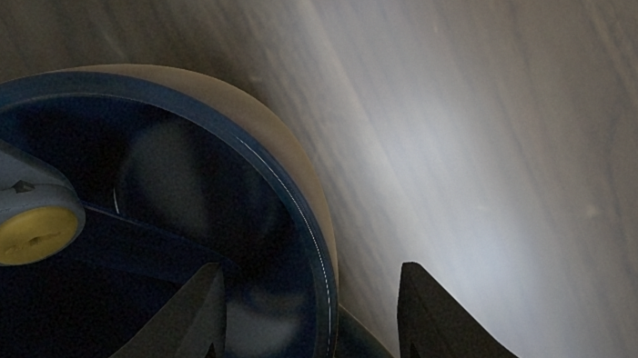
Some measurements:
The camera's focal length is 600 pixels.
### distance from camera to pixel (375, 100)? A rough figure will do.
Somewhere near 20 cm.

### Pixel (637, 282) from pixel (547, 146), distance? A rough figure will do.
Roughly 6 cm.

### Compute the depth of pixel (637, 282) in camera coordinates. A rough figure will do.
Its depth is about 21 cm.

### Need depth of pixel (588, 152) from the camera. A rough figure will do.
I'd estimate 21 cm.

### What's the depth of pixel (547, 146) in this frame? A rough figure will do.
That's 20 cm.

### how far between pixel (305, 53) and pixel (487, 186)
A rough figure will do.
~8 cm

